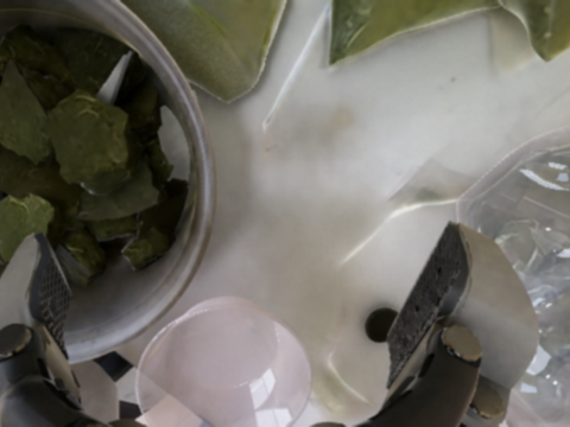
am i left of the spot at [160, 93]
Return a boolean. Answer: False
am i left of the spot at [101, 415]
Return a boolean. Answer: False
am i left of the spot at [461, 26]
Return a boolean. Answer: True
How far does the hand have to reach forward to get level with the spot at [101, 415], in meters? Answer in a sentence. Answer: Along the tool axis, the spot at [101, 415] sits beyond the tool tip by 0.048 meters.
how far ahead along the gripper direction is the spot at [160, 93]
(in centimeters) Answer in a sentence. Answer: In the gripper's forward direction, the gap from the tips to the spot at [160, 93] measures 20.1 centimeters.
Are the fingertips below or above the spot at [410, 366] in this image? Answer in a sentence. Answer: The fingertips appear above the spot at [410, 366] in the image.
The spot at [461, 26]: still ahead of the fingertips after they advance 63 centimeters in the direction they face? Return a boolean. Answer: False
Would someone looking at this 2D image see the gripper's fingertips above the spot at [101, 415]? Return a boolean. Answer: True.
